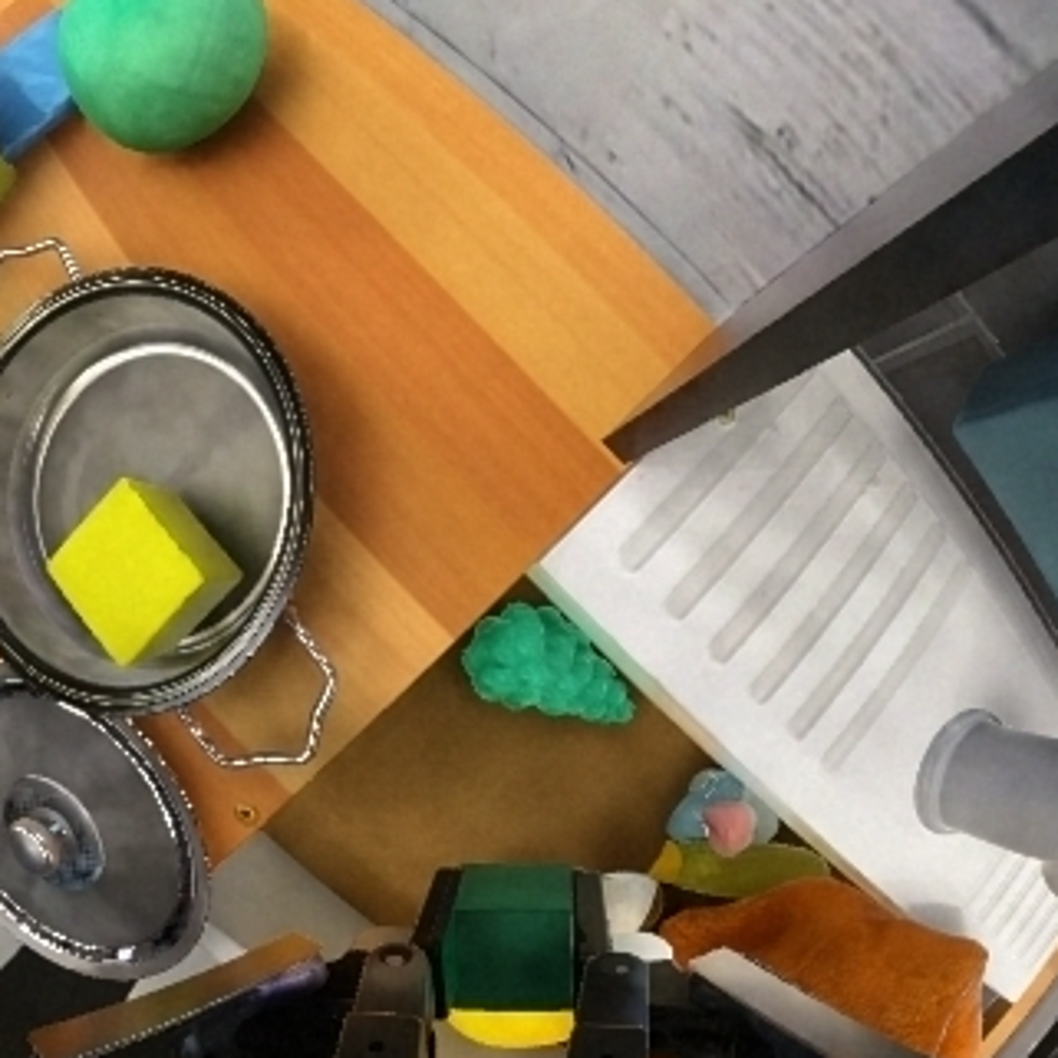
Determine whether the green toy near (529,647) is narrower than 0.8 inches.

no

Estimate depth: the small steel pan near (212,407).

6 inches

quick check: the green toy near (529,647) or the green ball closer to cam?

the green ball

